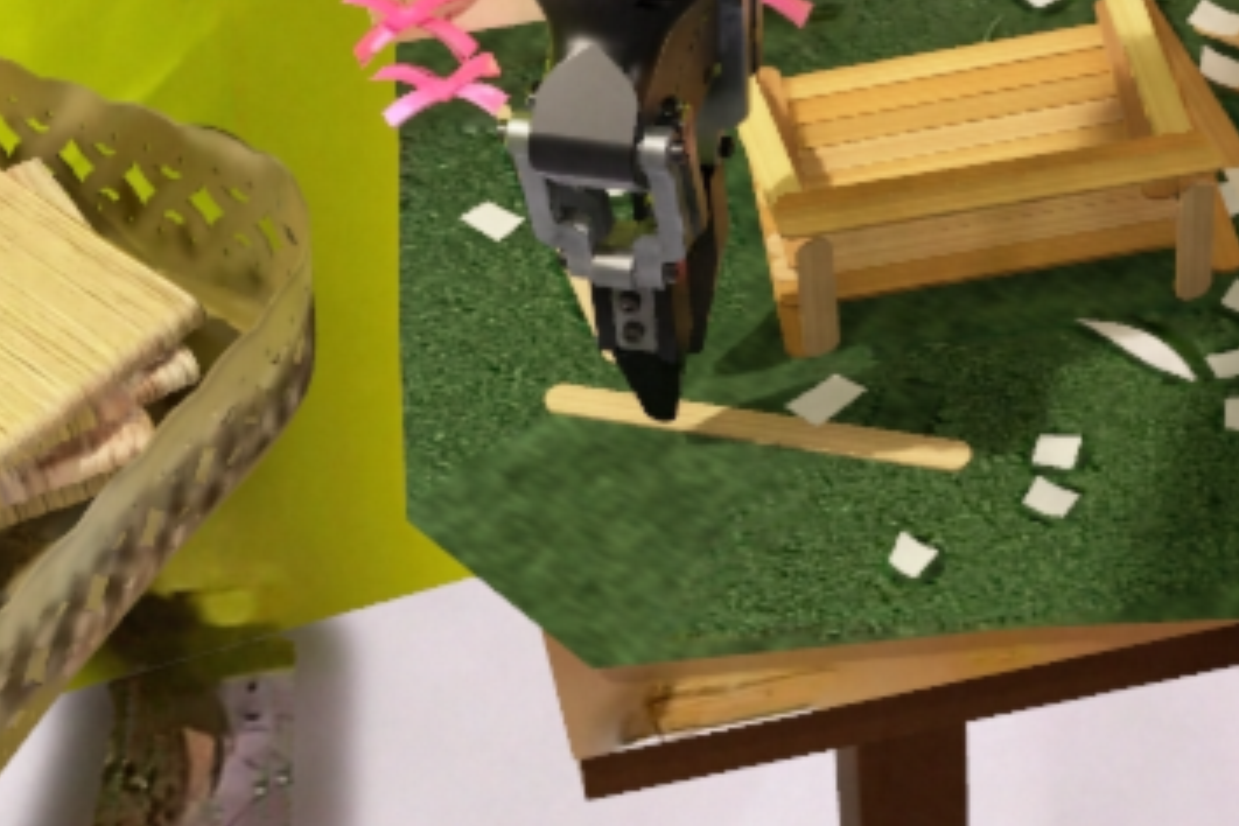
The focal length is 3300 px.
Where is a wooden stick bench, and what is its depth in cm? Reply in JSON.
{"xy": [1065, 173], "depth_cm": 82.0}
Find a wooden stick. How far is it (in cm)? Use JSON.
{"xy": [750, 425], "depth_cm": 82.8}
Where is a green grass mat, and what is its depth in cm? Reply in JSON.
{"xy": [484, 348], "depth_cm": 85.8}
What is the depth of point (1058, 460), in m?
0.81
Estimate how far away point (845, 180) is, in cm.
88.4
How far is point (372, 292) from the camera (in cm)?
117.3
